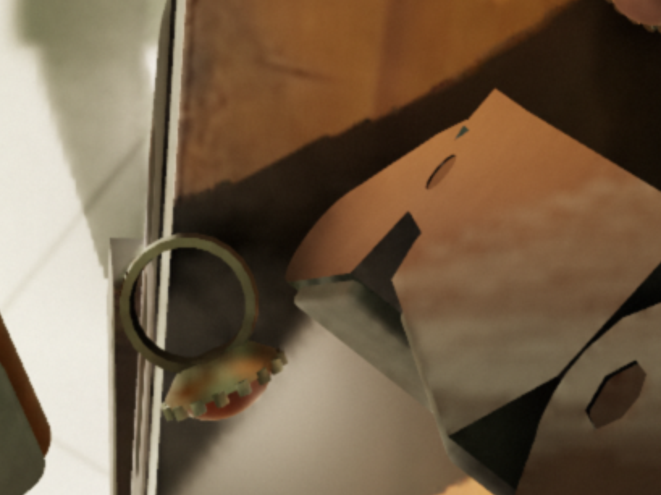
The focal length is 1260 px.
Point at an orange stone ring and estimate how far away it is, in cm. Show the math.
Position in the image: (244, 366)
Opposite edges: (158, 240), (240, 412)
Apparent size = sqrt((240 - 158)^2 + (412 - 240)^2) = 191 px
True size ≈ 2.9 cm
Depth = focal length * true size / apparent size = 1260 * 2.9 / 191 = 19.1 cm
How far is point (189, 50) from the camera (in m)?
0.191
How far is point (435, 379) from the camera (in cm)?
10.2
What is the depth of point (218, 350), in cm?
19.9
